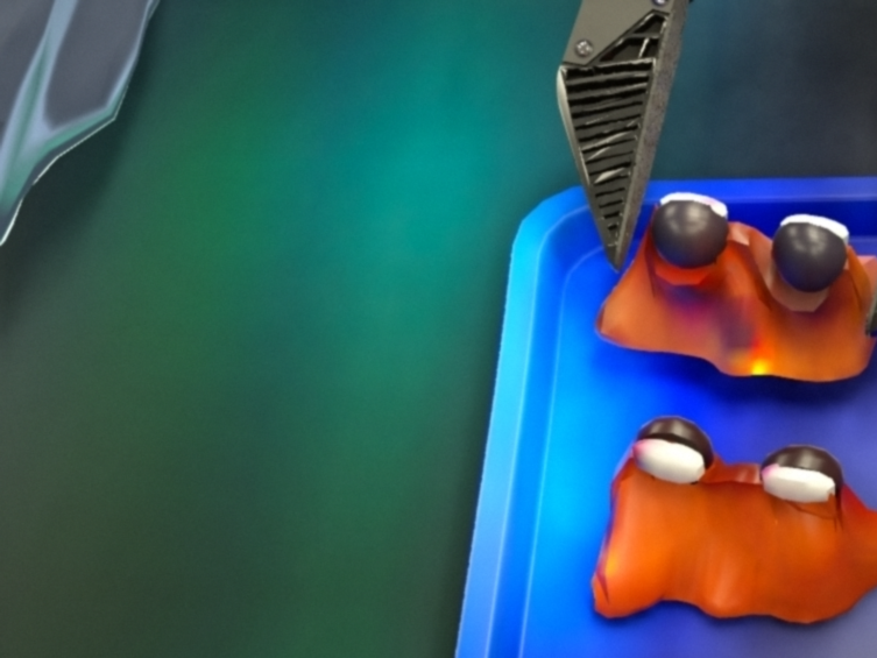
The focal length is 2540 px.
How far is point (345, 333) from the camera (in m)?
0.720
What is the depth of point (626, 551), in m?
0.633
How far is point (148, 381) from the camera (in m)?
0.714
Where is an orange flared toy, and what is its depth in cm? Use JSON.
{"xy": [815, 322], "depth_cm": 66.2}
